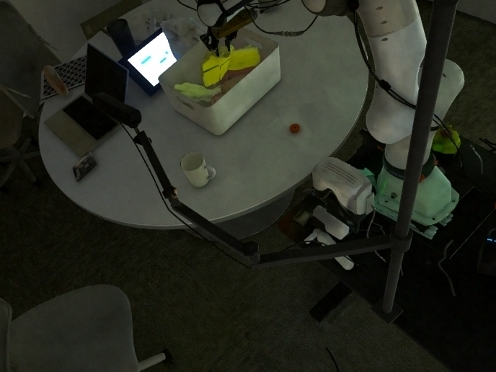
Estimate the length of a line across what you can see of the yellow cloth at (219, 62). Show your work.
Real size ≈ 21.2 cm
Edges: (200, 73), (253, 46)
Apparent size = √((253 − 200)² + (73 − 46)²) = 59 px
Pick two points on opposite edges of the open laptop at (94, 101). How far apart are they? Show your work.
Real size ≈ 38.6 cm
Edges: (69, 147), (117, 62)
Apparent size = √((117 − 69)² + (147 − 62)²) = 98 px
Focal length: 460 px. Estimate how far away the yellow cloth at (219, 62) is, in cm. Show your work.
Distance = focal length × real size / apparent size = 460 × 21.2 / 59 = 165.3 cm
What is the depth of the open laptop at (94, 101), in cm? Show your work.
Distance = focal length × real size / apparent size = 460 × 38.6 / 98 = 181.2 cm
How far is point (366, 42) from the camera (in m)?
2.836
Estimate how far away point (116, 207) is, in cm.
163.2
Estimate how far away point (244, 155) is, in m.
1.629
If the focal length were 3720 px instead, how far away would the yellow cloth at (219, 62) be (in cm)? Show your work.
Distance = focal length × real size / apparent size = 3720 × 21.2 / 59 = 1336.7 cm
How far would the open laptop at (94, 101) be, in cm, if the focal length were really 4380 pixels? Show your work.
Distance = focal length × real size / apparent size = 4380 × 38.6 / 98 = 1725.2 cm
